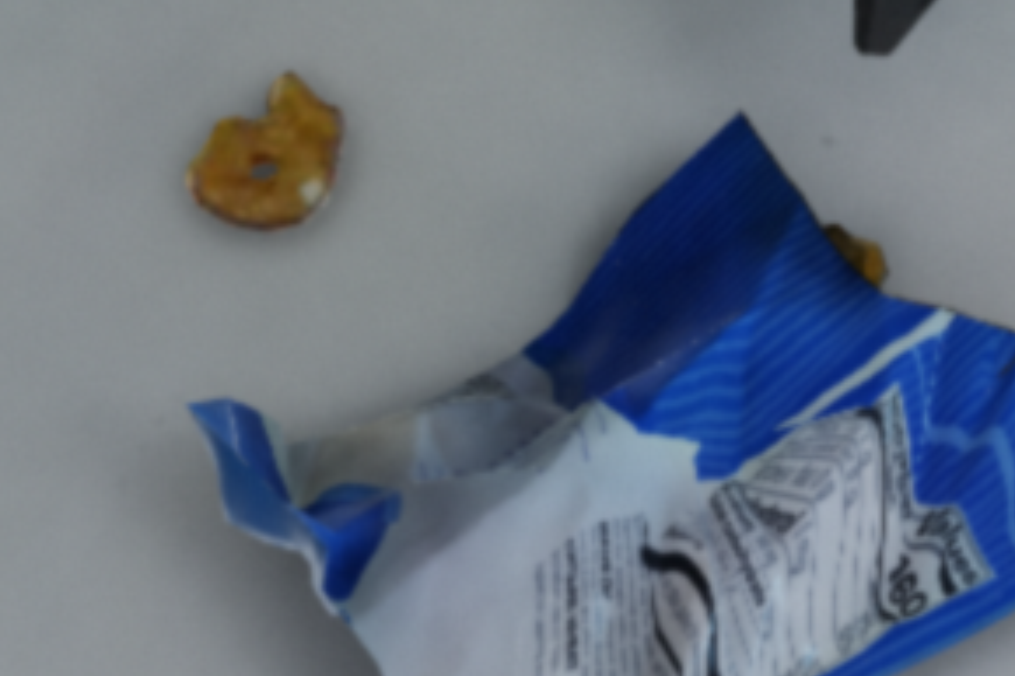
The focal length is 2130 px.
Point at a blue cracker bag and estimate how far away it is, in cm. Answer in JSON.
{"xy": [757, 352], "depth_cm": 46.0}
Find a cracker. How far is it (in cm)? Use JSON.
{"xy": [257, 204], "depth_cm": 53.2}
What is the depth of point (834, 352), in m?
0.46
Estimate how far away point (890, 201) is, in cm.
51.7
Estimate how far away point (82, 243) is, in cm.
53.7
